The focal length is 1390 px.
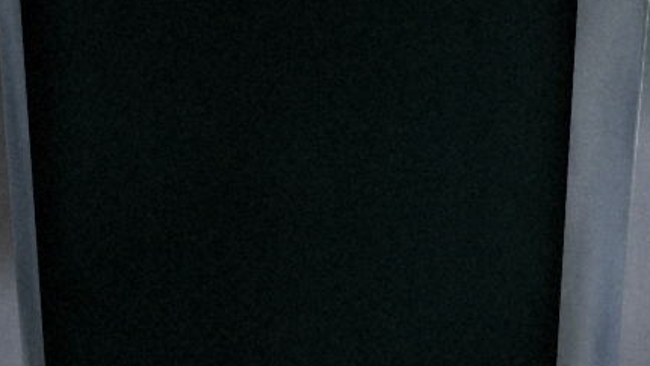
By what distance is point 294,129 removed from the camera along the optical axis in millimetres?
91

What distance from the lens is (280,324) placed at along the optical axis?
96 millimetres

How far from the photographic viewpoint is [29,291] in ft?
0.276

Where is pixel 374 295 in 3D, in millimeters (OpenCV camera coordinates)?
(3, 8, 96)

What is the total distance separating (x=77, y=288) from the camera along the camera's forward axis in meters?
0.093

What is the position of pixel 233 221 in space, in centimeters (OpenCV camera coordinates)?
(-0.6, 0.3, 9.3)

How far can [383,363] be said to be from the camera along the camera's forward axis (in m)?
0.098

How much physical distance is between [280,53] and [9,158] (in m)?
0.021

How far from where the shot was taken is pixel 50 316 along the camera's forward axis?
0.307 ft

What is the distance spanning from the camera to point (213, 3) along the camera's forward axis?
3.45 inches

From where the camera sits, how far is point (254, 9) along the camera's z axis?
0.088m

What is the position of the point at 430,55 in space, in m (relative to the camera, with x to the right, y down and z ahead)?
(0.007, -0.008, 0.090)

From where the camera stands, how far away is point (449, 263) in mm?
96
